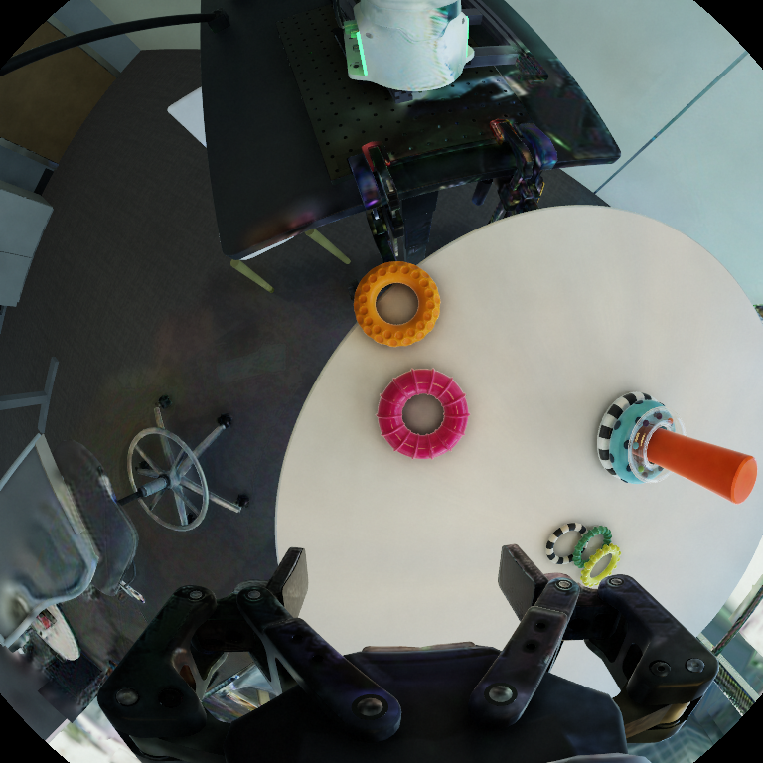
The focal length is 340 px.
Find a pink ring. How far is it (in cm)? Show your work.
Position in the image: (384, 416)
Edge pixels: (376, 416), (468, 412)
Size in pixels = √((468 − 376)² + (416 − 412)²) = 92 px
True size ≈ 9.3 cm
Distance = focal length × true size / size in pixels = 340 × 9.3 / 92 = 34.4 cm
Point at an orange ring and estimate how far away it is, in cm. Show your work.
Position in the image: (420, 286)
Edge pixels: (353, 304), (440, 304)
Size in pixels = 440 − 353 = 87 px
True size ≈ 8.7 cm
Distance = focal length × true size / size in pixels = 340 × 8.7 / 87 = 34.0 cm
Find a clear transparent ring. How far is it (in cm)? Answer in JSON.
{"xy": [640, 432], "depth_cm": 27.0}
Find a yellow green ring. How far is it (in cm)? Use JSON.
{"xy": [616, 554], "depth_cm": 33.2}
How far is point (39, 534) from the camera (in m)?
0.604
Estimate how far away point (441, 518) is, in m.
0.364
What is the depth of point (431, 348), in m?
0.353
